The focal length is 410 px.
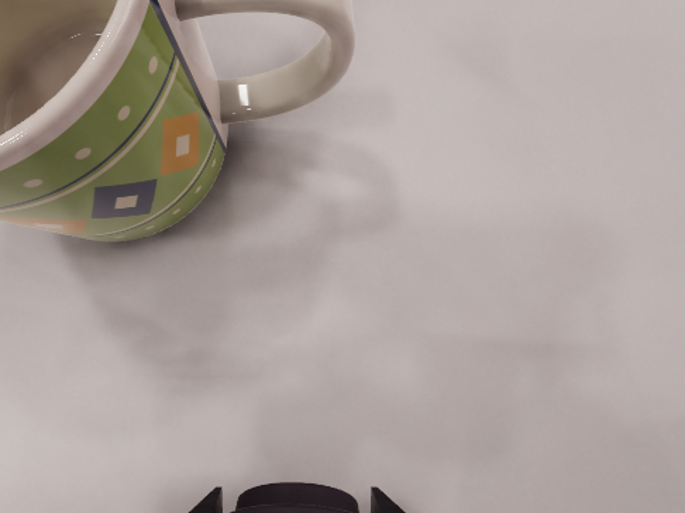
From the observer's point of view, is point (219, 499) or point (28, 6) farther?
point (28, 6)

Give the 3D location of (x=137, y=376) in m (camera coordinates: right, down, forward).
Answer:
(-0.069, 0.040, 0.126)

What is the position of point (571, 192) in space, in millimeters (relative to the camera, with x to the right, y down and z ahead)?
(77, -22, 153)

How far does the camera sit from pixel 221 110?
0.121 m

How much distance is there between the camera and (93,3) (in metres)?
0.121

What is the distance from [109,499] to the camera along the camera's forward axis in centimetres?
12.2

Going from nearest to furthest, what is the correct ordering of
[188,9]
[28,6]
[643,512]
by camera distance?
[188,9], [28,6], [643,512]

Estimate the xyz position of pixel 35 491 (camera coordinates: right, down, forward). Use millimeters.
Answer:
(-98, 74, 117)

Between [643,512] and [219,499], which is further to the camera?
[643,512]

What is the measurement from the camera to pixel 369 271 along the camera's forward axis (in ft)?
0.467

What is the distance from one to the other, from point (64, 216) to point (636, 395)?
177 millimetres

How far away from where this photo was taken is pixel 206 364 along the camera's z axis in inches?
4.92

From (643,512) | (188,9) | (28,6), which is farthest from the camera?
(643,512)

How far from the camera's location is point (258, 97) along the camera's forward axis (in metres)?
0.122

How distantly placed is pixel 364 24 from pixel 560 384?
5.61 inches

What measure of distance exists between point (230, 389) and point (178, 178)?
0.070 meters

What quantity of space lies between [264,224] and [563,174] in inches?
4.17

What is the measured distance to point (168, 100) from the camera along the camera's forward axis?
8.0 centimetres

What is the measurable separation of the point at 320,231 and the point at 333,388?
0.053 meters

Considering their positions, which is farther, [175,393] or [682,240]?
[682,240]

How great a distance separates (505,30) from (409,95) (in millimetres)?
43

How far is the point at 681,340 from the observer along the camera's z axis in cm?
15.1

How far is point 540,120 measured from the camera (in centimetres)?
15.6
